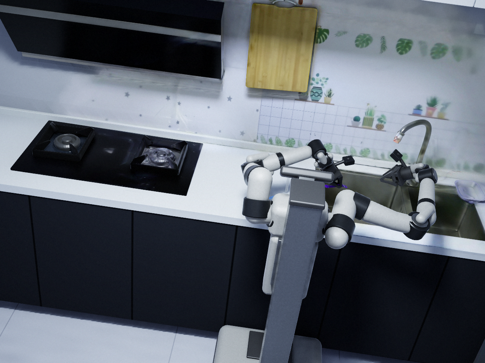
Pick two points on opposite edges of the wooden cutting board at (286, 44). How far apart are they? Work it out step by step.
Physical span ≈ 27.0 cm
Opposite edges: (249, 42), (312, 47)
Span in pixels = √((312 − 249)² + (47 − 42)²) = 63 px
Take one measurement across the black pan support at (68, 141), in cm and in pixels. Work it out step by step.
Physical span ≈ 21.9 cm
Opposite edges: (39, 138), (88, 144)
Span in pixels = √((88 − 39)² + (144 − 138)²) = 49 px
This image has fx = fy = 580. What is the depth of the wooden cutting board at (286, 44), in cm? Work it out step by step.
Distance from the camera = focal length × physical span ÷ span in pixels = 580 × 27.0 ÷ 63 = 248.6 cm
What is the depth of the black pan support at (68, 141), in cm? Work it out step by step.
Distance from the camera = focal length × physical span ÷ span in pixels = 580 × 21.9 ÷ 49 = 259.2 cm
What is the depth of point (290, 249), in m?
1.889
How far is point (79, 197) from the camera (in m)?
2.418
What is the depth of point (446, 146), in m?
2.729
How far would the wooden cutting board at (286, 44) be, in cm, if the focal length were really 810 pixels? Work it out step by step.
Distance from the camera = focal length × physical span ÷ span in pixels = 810 × 27.0 ÷ 63 = 347.1 cm
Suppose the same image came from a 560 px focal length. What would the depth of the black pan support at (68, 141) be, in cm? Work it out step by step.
Distance from the camera = focal length × physical span ÷ span in pixels = 560 × 21.9 ÷ 49 = 250.3 cm
